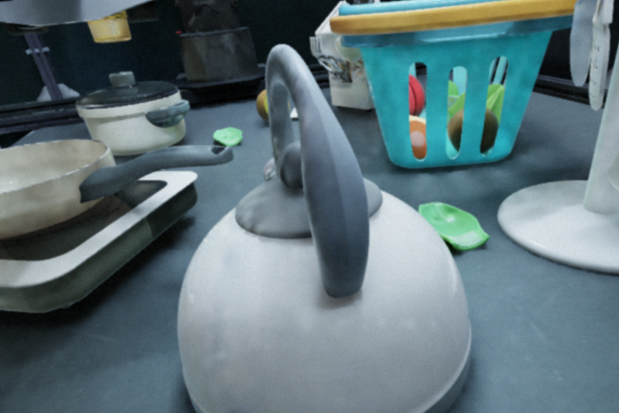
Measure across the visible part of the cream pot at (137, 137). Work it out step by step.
Real size ≈ 10.6 cm
Edge pixels: (90, 133), (183, 117)
Apparent size = √((183 − 90)² + (133 − 117)²) = 94 px
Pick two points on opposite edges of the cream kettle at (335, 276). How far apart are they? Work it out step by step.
Real size ≈ 10.5 cm
Edge pixels: (211, 229), (471, 328)
Apparent size = √((471 − 211)² + (328 − 229)²) = 278 px
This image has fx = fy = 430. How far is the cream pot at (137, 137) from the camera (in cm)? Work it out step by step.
Depth = focal length × real size / apparent size = 430 × 10.6 / 94 = 48.5 cm
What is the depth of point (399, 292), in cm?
14.2
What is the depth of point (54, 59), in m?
0.837
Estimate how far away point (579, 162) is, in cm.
37.0
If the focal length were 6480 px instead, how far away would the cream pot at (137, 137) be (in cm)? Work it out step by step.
Depth = focal length × real size / apparent size = 6480 × 10.6 / 94 = 730.7 cm
